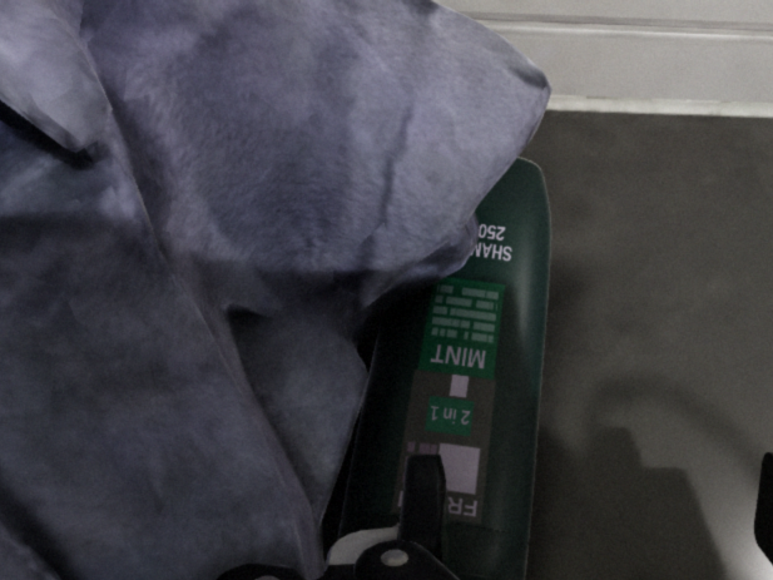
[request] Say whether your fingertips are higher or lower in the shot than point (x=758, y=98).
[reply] The fingertips are lower in the shot.
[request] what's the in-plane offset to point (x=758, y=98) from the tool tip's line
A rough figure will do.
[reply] The gripper is lined up with point (x=758, y=98) once it moves 9 cm right and 8 cm up.
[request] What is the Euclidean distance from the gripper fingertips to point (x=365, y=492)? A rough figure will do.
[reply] The separation between the fingertips and point (x=365, y=492) measures 6 cm.
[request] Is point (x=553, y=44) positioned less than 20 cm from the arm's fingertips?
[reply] yes
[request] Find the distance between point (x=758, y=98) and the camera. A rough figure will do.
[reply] The photo places point (x=758, y=98) at a depth of 29 cm.
